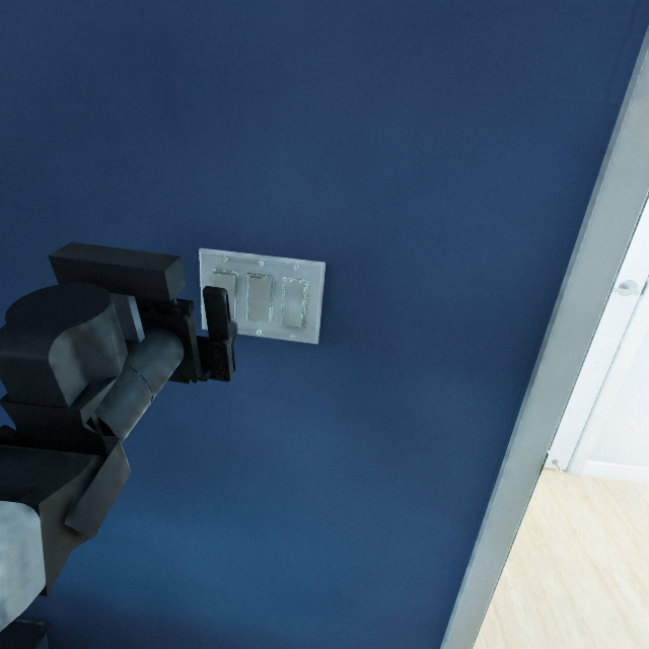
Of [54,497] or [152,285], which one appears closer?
[54,497]

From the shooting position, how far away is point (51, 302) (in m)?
0.249

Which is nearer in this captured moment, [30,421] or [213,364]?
[30,421]

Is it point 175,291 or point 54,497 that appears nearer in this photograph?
point 54,497

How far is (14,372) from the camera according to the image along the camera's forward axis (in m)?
0.224

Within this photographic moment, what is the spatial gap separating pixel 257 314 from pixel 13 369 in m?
0.320

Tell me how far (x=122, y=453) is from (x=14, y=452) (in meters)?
0.058

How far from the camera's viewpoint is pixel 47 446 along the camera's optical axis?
264 mm

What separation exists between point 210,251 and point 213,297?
171mm

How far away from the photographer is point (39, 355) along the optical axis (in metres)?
0.217

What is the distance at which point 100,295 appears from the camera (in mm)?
259

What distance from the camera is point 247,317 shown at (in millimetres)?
533

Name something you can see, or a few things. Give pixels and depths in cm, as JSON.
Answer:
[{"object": "wall light switch", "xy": [310, 305], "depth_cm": 51.8}, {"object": "switch paddle", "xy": [292, 292], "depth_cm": 51.1}]

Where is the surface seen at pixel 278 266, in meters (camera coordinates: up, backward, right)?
(0.073, -0.501, -0.058)

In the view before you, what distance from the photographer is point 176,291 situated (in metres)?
0.301

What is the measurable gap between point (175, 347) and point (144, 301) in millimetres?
48

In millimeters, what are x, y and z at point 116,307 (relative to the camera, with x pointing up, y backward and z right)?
(13, -307, -161)

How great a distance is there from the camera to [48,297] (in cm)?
25.3
